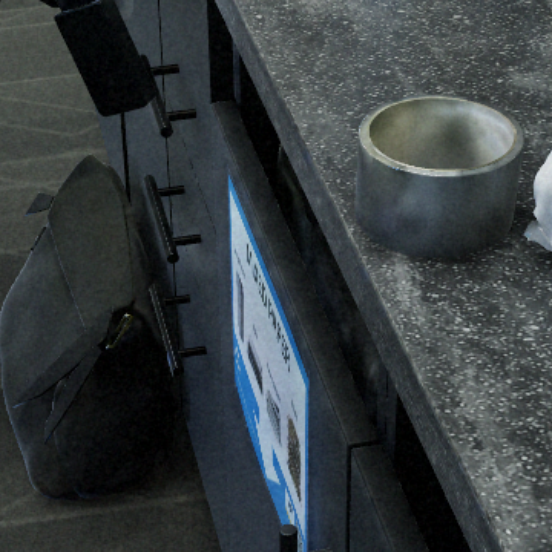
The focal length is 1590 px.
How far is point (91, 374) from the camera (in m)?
1.883
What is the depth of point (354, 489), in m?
0.979
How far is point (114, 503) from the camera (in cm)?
195.0
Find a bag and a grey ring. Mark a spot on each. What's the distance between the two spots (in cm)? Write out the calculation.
Bag: pixel (109, 377), depth ~ 187.8 cm
Grey ring: pixel (420, 206), depth ~ 80.2 cm
Offset in the image plane ~ 21.8 cm
Depth offset = 187.8 - 80.2 = 107.6 cm
Distance = sqrt(offset in the image plane**2 + depth offset**2) = sqrt(21.8**2 + 107.6**2) = 109.8 cm
